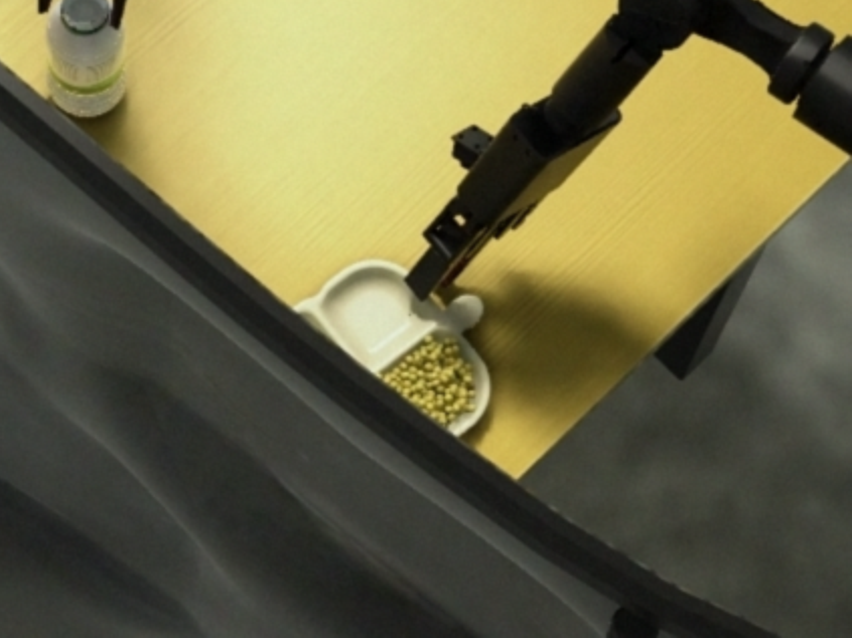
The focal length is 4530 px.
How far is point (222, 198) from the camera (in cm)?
353.0
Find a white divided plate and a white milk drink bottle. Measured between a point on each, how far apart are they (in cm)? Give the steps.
White divided plate: pixel (361, 327), depth ~ 349.3 cm
White milk drink bottle: pixel (89, 43), depth ~ 340.4 cm
Difference across the image ~ 30.3 cm
Depth difference = 349.3 - 340.4 = 8.9 cm
Distance = sqrt(difference across the image**2 + depth difference**2) = sqrt(30.3**2 + 8.9**2) = 31.6 cm
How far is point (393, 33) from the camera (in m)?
3.570
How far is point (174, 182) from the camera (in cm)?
353.4
